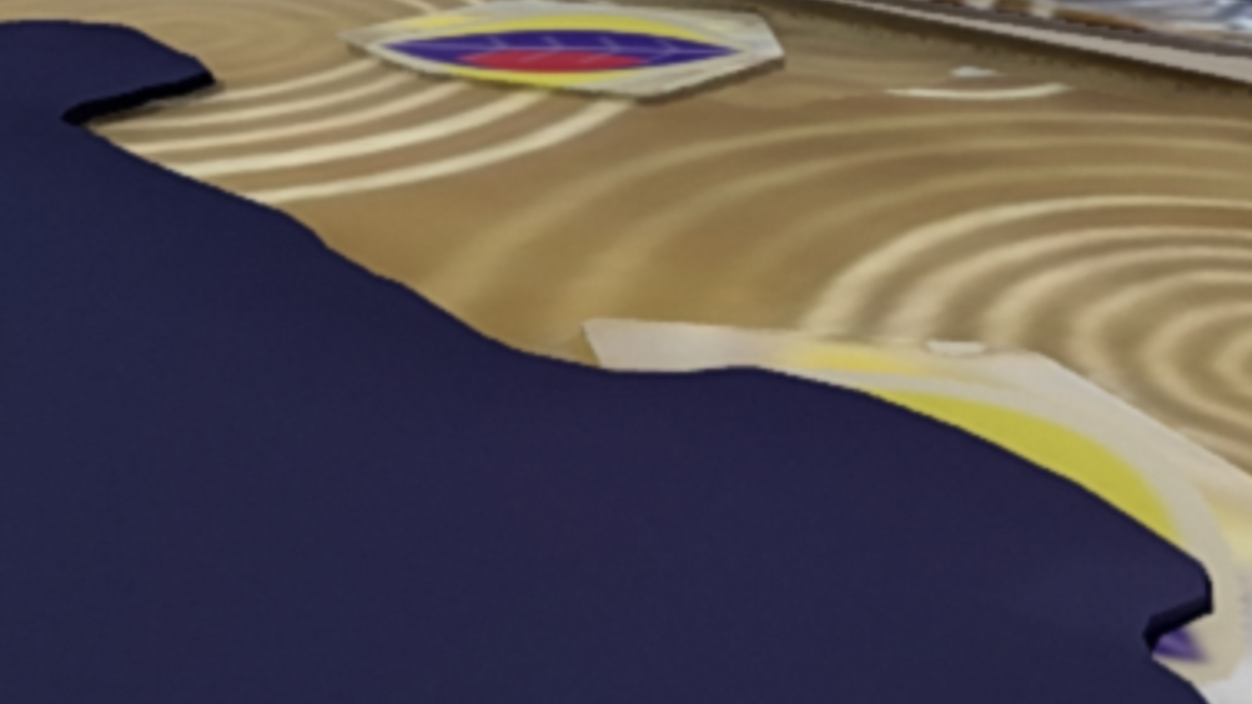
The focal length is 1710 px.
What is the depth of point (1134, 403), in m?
0.171
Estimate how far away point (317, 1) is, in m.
0.304
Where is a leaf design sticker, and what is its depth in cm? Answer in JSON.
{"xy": [443, 41], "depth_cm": 27.6}
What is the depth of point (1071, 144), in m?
0.256
